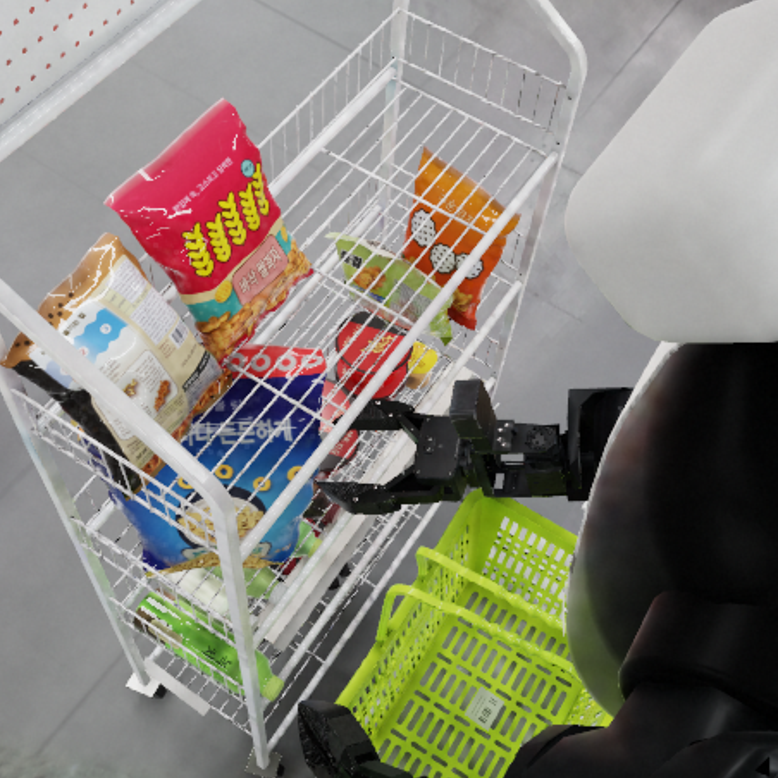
(1) Width of the red snack bag located at x=234, y=262 please. Use inches.
Solution: around 5.6 in
(2) How far from the camera would you say the red snack bag located at x=234, y=262 is? Use inches.
Solution: around 40.2 in
(3) Give me the range from the camera to the green basket. Use inches.
Solution: around 46.2 in
